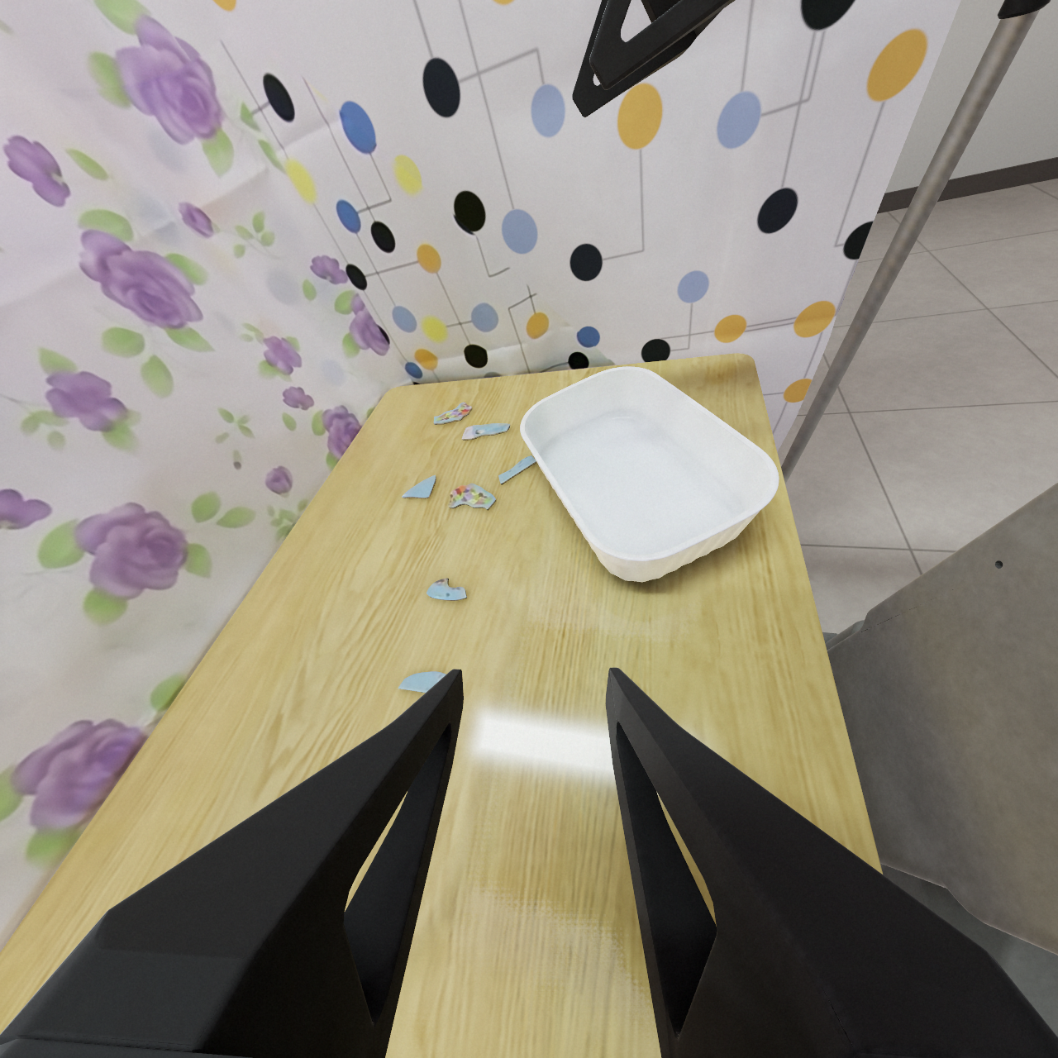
| the white storage bin at x=634, y=431 real width | 171mm. |
